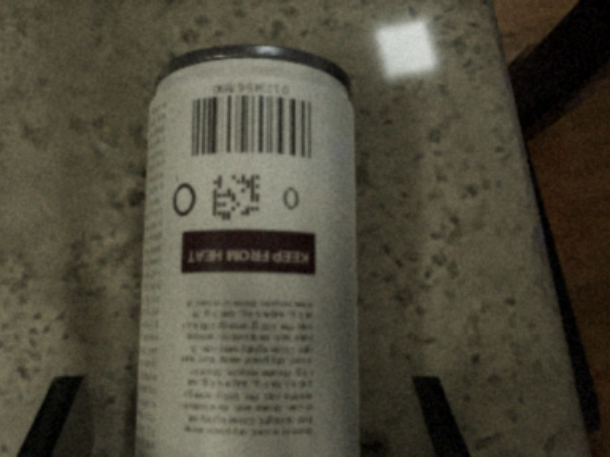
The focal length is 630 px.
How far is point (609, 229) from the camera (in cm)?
106.0
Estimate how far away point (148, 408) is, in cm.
13.8
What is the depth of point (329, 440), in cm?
13.3
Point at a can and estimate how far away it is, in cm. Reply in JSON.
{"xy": [207, 294], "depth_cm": 13.3}
